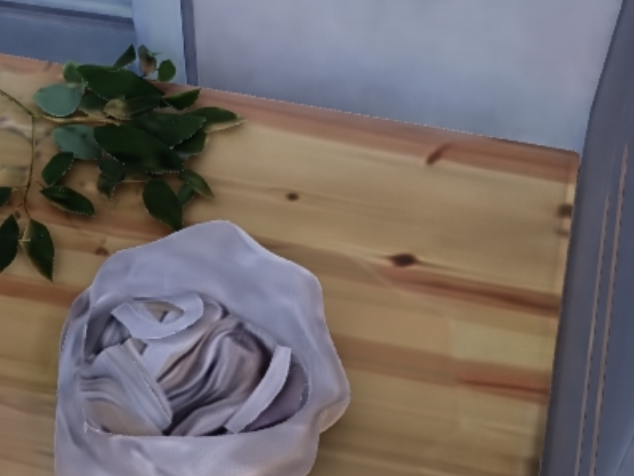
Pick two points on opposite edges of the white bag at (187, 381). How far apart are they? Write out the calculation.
Real size ~ 26.0 cm
Opposite edges: (56, 419), (332, 341)
Apparent size = sqrt((332 - 56)**2 + (419 - 341)**2) = 287 px
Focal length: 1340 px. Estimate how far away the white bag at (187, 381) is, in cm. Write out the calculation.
Distance from the camera = focal length * real size / apparent size = 1340 * 26.0 / 287 = 121.4 cm
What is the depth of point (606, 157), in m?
1.24
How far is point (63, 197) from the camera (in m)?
1.41
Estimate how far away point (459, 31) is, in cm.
143.9
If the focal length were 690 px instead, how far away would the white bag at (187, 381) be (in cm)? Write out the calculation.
Distance from the camera = focal length * real size / apparent size = 690 * 26.0 / 287 = 62.5 cm
